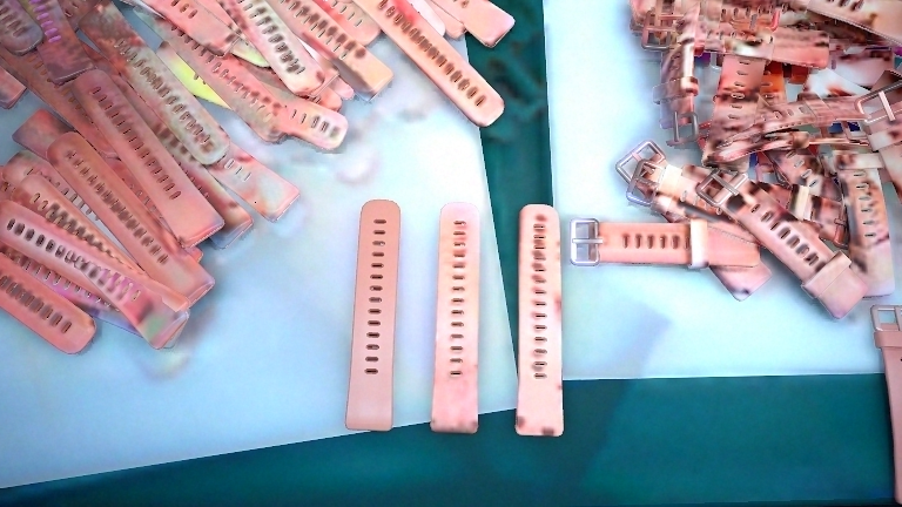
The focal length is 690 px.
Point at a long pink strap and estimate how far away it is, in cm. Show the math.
Position in the image: (362, 393)
Opposite edges: (368, 430), (377, 199)
Size in the image = √((377 − 368)² + (430 − 199)²) = 231 px
Physical size ≈ 10.2 cm
Depth = focal length × physical size ÷ size in the image = 690 × 10.2 ÷ 231 = 30.5 cm
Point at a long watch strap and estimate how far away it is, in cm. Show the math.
Position in the image: (545, 400)
Opposite edges: (539, 204), (539, 435)
Size in the image = 435 − 204 = 231 px
Physical size ≈ 10.2 cm
Depth = focal length × physical size ÷ size in the image = 690 × 10.2 ÷ 231 = 30.5 cm
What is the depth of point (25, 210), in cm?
30.1
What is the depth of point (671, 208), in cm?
31.0
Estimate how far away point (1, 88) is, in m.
0.324
